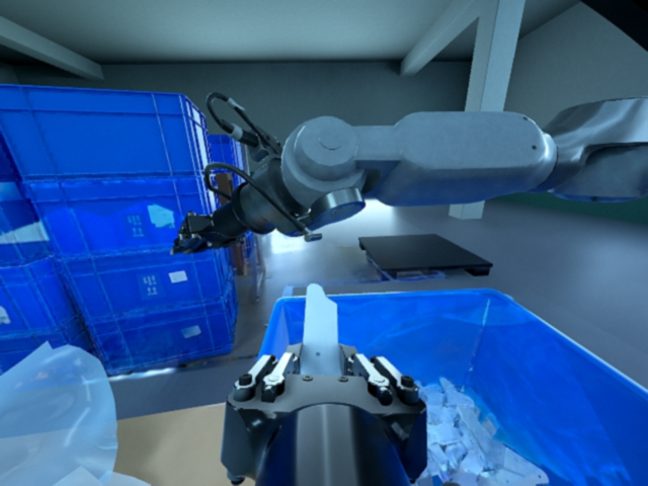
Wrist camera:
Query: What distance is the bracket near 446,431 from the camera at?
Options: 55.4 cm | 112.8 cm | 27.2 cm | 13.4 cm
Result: 55.4 cm
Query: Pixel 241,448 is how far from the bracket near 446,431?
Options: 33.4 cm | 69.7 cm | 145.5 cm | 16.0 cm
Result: 69.7 cm
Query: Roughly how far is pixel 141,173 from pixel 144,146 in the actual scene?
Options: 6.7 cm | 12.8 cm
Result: 12.8 cm
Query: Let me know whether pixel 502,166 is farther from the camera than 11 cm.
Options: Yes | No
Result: Yes
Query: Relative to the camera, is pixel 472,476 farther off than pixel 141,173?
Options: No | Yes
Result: No
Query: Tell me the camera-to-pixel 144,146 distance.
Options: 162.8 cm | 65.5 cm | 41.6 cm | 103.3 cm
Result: 103.3 cm
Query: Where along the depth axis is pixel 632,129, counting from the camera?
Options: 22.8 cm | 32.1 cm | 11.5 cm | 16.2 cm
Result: 22.8 cm
